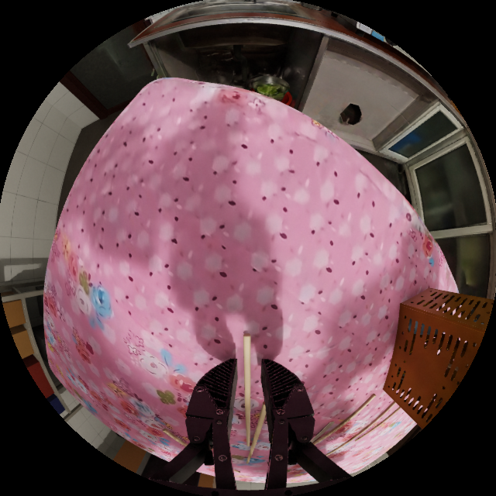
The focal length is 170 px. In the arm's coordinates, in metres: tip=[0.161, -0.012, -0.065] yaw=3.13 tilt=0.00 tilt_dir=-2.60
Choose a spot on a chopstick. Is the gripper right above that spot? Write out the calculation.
Chopstick: at (254, 442)
Where the gripper would land: (249, 364)
Gap right in the image: about 0.009 m
Gap up in the image: about -0.169 m
Image right, in the arm's axes = (cos(yaw), sin(yaw)) = (cos(3.13), sin(3.13)) = (-1.000, 0.012)
Image up, in the arm's axes = (-sin(yaw), cos(yaw)) = (-0.012, -1.000)
Move = gap right * image right + gap up * image up = 0.009 * (-1.000, 0.012) + (-0.169) * (-0.012, -1.000) = (-0.007, 0.169) m
Goal = tip + move = (0.161, -0.012) + (-0.007, 0.169) = (0.154, 0.157) m
Length of the move = sqrt((-0.007)^2 + 0.169^2) = 0.169 m
Lined up (within 0.02 m)? 0.169 >= 0.02, so no
